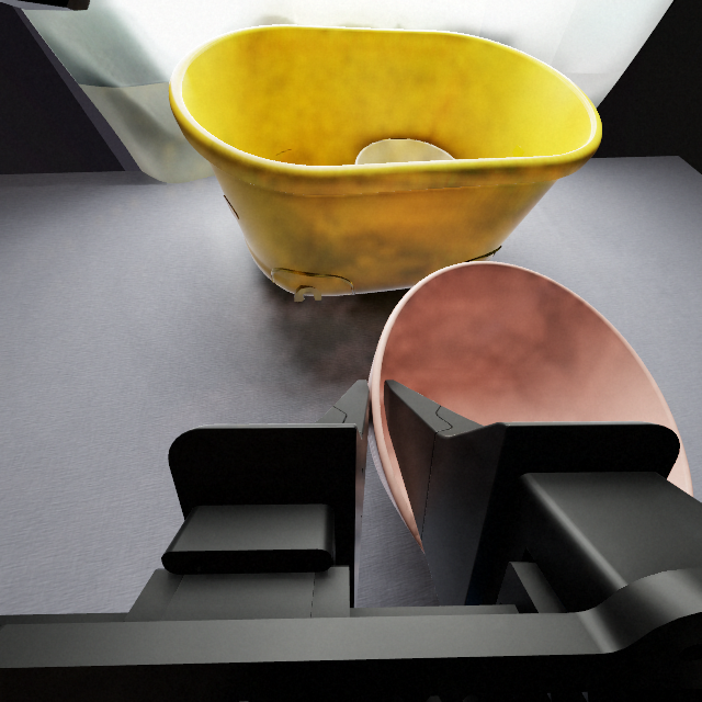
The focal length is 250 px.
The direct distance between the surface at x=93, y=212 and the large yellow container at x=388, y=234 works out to 35.7 cm.
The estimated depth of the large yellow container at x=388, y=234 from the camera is 18.1 cm.
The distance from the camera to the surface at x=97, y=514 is 17.4 cm.
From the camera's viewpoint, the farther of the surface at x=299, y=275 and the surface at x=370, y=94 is the surface at x=370, y=94.
